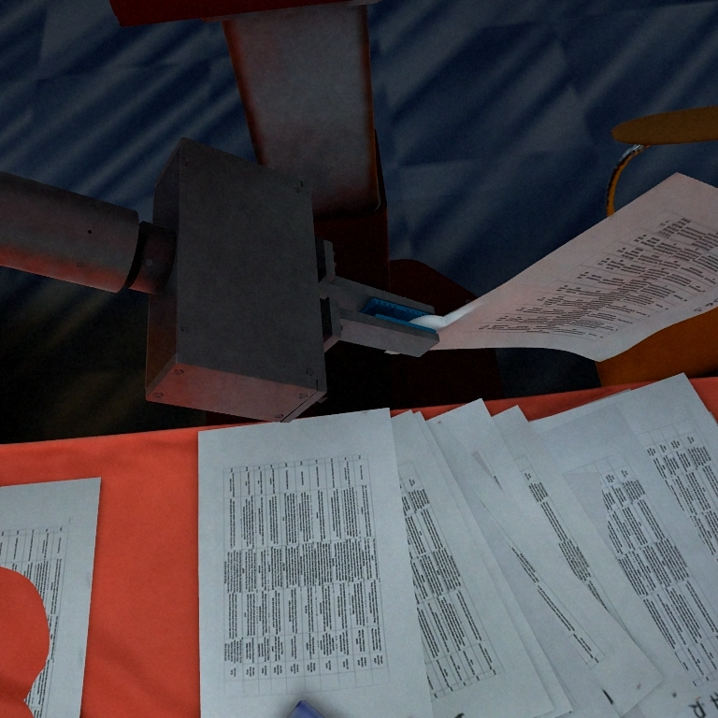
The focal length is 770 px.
[request] please estimate depth for the white sheet seen at (x=47, y=556)
Answer in m. Just the number.
[reply] 0.807
[request] Check whether the distance from the camera to point (x=6, y=477) is below 0.39 meters.
[reply] no
[request] Which is at less depth: point (x=714, y=385) or point (x=220, y=678)?
[reply] point (x=220, y=678)
